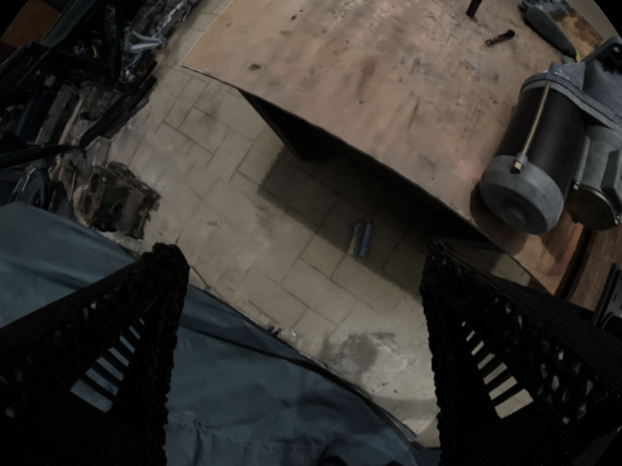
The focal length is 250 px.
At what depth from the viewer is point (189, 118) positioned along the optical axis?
811 mm

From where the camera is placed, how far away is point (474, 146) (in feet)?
0.759

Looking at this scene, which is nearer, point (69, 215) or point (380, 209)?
point (380, 209)

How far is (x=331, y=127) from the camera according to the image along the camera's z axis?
0.257 meters

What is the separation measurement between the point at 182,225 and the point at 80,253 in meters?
0.397

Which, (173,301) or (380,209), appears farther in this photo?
(380,209)

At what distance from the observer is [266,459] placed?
0.376 meters

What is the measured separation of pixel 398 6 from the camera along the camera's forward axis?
236mm

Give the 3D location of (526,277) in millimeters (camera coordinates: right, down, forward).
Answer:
(732, 153, 631)

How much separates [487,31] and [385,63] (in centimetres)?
19.0

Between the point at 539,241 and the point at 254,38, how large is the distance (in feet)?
1.491

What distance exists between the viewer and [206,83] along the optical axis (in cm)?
79.9

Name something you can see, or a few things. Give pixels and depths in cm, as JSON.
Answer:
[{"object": "engine block", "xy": [125, 205], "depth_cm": 78.4}]

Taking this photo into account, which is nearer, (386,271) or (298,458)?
(298,458)

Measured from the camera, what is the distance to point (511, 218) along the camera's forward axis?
7.22 inches

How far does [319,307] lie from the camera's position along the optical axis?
74.7cm

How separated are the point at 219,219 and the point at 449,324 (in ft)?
2.657

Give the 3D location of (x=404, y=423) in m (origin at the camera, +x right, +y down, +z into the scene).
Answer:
(0.347, 0.707, 0.705)
